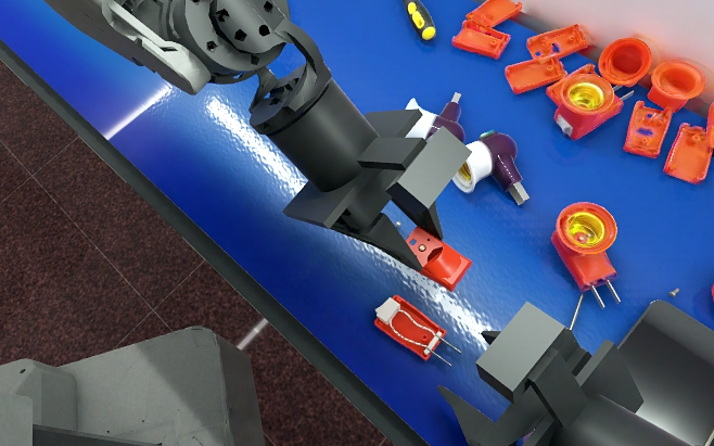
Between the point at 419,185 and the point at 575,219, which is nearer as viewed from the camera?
the point at 419,185

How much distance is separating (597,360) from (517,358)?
0.261 feet

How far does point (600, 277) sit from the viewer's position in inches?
17.19

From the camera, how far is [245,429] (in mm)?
1014

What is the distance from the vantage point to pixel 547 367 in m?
0.272

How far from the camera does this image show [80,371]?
1.027 m

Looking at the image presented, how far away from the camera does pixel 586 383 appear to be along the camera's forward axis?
320 mm

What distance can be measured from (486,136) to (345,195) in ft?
0.643

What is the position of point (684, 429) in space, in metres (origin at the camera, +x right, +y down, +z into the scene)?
(0.229, 0.144, 0.393)

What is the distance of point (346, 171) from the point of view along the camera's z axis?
0.359 metres

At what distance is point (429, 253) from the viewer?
42.9 centimetres

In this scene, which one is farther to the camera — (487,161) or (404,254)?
(487,161)

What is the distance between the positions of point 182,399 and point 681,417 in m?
0.808

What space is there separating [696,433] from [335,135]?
323 millimetres

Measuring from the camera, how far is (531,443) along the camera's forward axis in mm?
309

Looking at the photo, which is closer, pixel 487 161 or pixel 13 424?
pixel 487 161

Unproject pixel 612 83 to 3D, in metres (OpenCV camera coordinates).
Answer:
(0.234, -0.129, 0.513)
